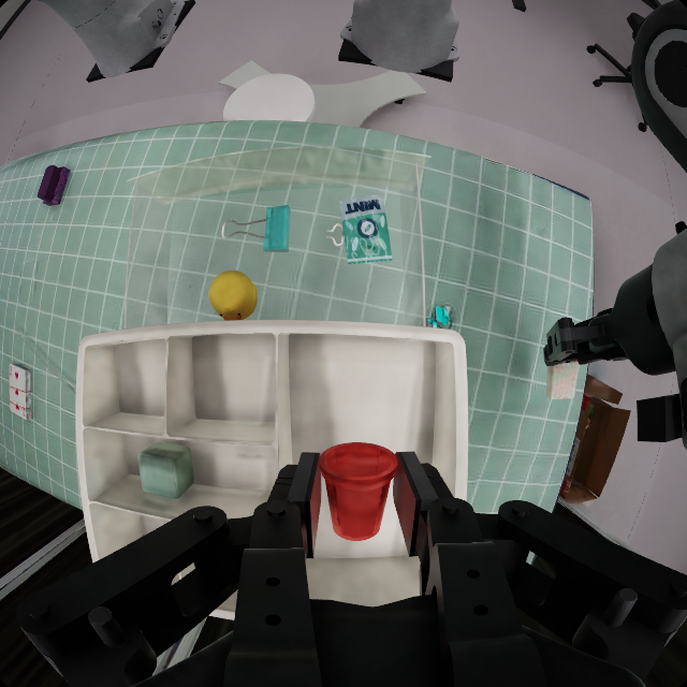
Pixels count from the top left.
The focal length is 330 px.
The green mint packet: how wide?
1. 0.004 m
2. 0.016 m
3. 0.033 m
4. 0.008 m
3
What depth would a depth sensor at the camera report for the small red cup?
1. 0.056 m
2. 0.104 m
2
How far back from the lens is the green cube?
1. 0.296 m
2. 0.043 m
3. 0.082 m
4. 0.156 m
4
